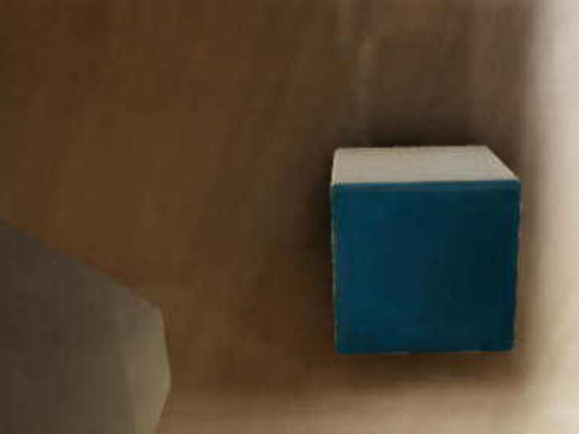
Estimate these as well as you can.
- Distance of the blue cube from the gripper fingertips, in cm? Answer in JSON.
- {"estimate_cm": 3.0}
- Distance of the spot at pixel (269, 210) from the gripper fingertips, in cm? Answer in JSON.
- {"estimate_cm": 6.1}
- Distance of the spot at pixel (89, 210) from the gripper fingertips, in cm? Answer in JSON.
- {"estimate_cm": 8.1}
